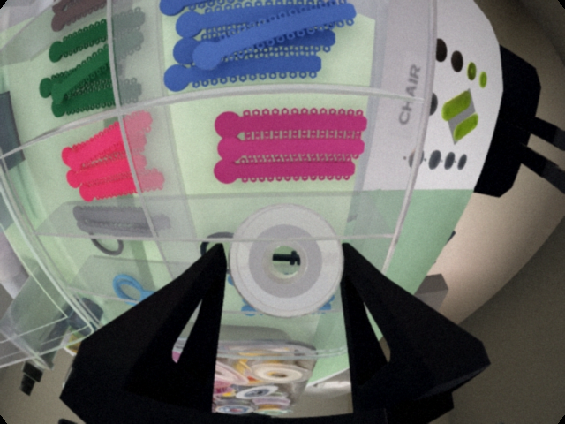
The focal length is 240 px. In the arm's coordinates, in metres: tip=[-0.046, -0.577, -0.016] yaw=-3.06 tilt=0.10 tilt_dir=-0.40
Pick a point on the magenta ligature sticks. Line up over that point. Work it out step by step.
Magenta ligature sticks: pixel (286, 146)
Where the gripper would land: (284, 236)
Gap right in the picture ≈ 0.001 m
Gap up in the picture ≈ 0.048 m
Picture right, in the arm's axes = (cos(yaw), sin(yaw)) = (cos(-3.06), sin(-3.06)) = (-0.997, -0.082)
Picture up, in the arm's axes = (-sin(yaw), cos(yaw)) = (0.082, -0.997)
Move = gap right × picture right + gap up × picture up = 0.001 × (-0.997, -0.082) + 0.048 × (0.082, -0.997) = (0.003, -0.048) m
Goal = tip + move = (-0.046, -0.577) + (0.003, -0.048) = (-0.043, -0.625) m
Distance to move = √(0.003² + (-0.048)²) = 0.048 m
Already lined up (within 0.02 m)? 0.048 ≥ 0.02, so no
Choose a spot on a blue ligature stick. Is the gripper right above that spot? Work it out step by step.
Blue ligature stick: pixel (185, 76)
Where the gripper would land: (284, 236)
Gap right in the picture ≈ -0.036 m
Gap up in the picture ≈ 0.078 m
Picture right, in the arm's axes = (cos(yaw), sin(yaw)) = (cos(-3.06), sin(-3.06)) = (-0.997, -0.082)
Picture up, in the arm's axes = (-sin(yaw), cos(yaw)) = (0.082, -0.997)
Move = gap right × picture right + gap up × picture up = -0.036 × (-0.997, -0.082) + 0.078 × (0.082, -0.997) = (0.042, -0.075) m
Goal = tip + move = (-0.046, -0.577) + (0.042, -0.075) = (-0.004, -0.652) m
Distance to move = √(0.042² + (-0.075)²) = 0.086 m
Lined up (within 0.02 m)? 0.086 ≥ 0.02, so no
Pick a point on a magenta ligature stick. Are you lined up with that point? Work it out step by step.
Magenta ligature stick: pixel (229, 127)
Where the gripper would land: (284, 236)
Gap right in the picture ≈ -0.021 m
Gap up in the picture ≈ 0.056 m
Picture right, in the arm's axes = (cos(yaw), sin(yaw)) = (cos(-3.06), sin(-3.06)) = (-0.997, -0.082)
Picture up, in the arm's axes = (-sin(yaw), cos(yaw)) = (0.082, -0.997)
Move = gap right × picture right + gap up × picture up = -0.021 × (-0.997, -0.082) + 0.056 × (0.082, -0.997) = (0.026, -0.054) m
Goal = tip + move = (-0.046, -0.577) + (0.026, -0.054) = (-0.020, -0.631) m
Distance to move = √(0.026² + (-0.054)²) = 0.060 m
Lined up (within 0.02 m)? 0.060 ≥ 0.02, so no
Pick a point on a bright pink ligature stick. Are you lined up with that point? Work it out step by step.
Bright pink ligature stick: pixel (73, 157)
Where the gripper would land: (284, 236)
Gap right in the picture ≈ -0.103 m
Gap up in the picture ≈ 0.054 m
Picture right, in the arm's axes = (cos(yaw), sin(yaw)) = (cos(-3.06), sin(-3.06)) = (-0.997, -0.082)
Picture up, in the arm's axes = (-sin(yaw), cos(yaw)) = (0.082, -0.997)
Move = gap right × picture right + gap up × picture up = -0.103 × (-0.997, -0.082) + 0.054 × (0.082, -0.997) = (0.107, -0.045) m
Goal = tip + move = (-0.046, -0.577) + (0.107, -0.045) = (0.061, -0.622) m
Distance to move = √(0.107² + (-0.045)²) = 0.116 m
Lined up (within 0.02 m)? 0.116 ≥ 0.02, so no
